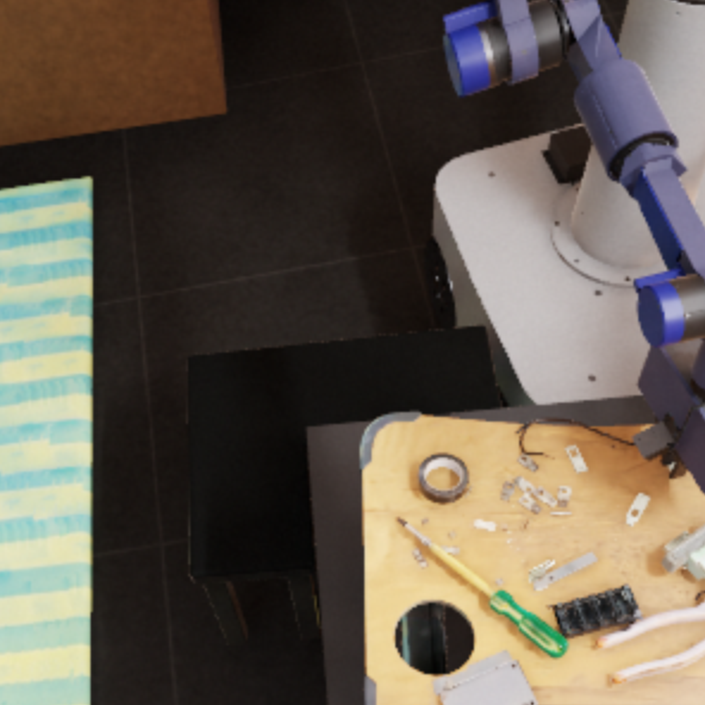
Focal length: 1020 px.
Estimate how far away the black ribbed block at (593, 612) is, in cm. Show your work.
Physical size ≈ 8.0 cm
Edge pixels: (557, 623), (635, 601)
Size in pixels = √((635 - 557)² + (623 - 601)²) = 81 px
Distance = focal length · physical size / size in pixels = 1020 · 8.0 / 81 = 100.7 cm
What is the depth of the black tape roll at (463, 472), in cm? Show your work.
Physical size ≈ 5.9 cm
Edge pixels: (443, 452), (443, 504)
Size in pixels = 504 - 452 = 52 px
Distance = focal length · physical size / size in pixels = 1020 · 5.9 / 52 = 115.7 cm
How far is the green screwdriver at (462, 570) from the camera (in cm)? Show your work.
Physical size ≈ 22.1 cm
Edge pixels: (395, 517), (564, 652)
Size in pixels = √((564 - 395)² + (652 - 517)²) = 216 px
Distance = focal length · physical size / size in pixels = 1020 · 22.1 / 216 = 104.4 cm
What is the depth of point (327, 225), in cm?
225.1
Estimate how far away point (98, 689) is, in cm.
180.2
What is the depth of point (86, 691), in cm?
179.1
